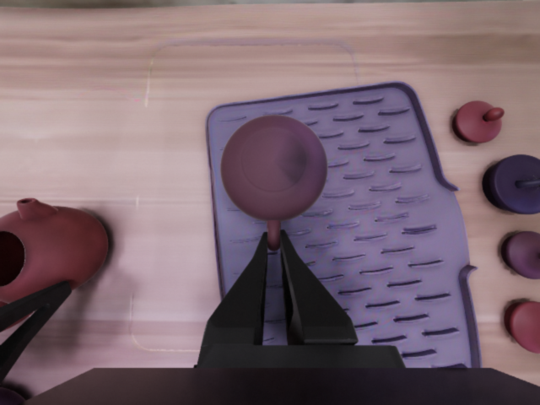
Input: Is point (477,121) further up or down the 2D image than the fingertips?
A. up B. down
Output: A.
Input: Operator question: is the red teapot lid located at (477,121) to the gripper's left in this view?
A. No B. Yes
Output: A.
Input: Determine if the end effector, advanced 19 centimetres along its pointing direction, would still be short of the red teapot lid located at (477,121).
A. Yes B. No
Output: B.
